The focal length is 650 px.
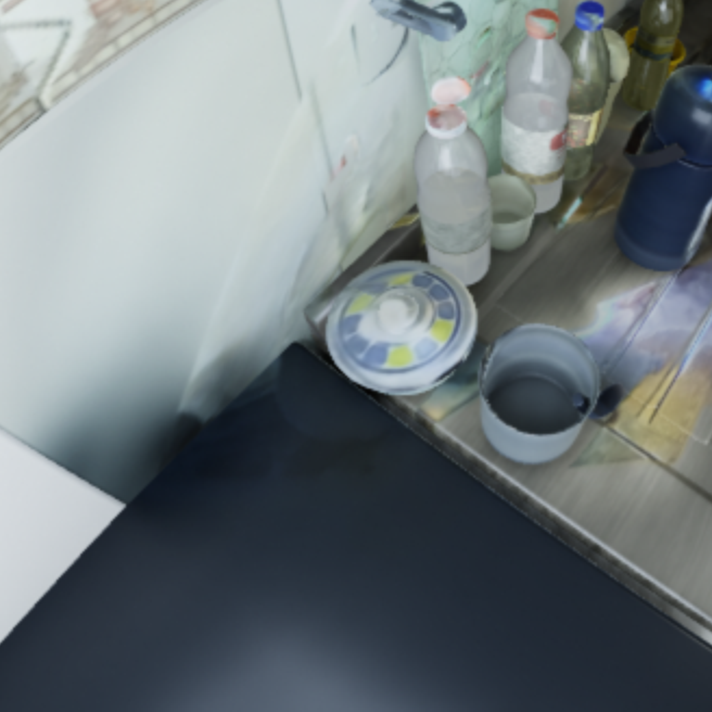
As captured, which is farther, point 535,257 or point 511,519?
point 535,257

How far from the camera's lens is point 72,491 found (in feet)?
1.913

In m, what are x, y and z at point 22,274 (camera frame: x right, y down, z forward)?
(-0.225, -0.051, 0.395)

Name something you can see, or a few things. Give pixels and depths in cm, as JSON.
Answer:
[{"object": "patterned bowl lid", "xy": [398, 346], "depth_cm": 65.2}, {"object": "clear bottle", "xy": [526, 74], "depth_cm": 61.6}, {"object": "dark blue thermos", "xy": [687, 166], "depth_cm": 58.8}]

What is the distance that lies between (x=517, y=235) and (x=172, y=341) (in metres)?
0.418

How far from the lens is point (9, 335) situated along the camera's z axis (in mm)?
416

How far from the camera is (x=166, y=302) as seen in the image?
1.737 ft

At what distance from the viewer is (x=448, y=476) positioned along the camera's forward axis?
64.6 cm

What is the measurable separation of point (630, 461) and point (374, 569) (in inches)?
11.40

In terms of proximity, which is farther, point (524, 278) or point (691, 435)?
point (524, 278)

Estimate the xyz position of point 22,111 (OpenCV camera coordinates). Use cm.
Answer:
(-19.5, -13.7, 32.2)

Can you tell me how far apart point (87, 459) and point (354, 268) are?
35.7 cm

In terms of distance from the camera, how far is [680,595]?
1.855 ft

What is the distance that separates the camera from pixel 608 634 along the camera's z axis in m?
0.550

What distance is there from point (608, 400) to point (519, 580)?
199mm

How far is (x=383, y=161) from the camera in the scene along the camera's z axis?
64.8 centimetres

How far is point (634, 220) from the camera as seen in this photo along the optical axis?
2.303 ft
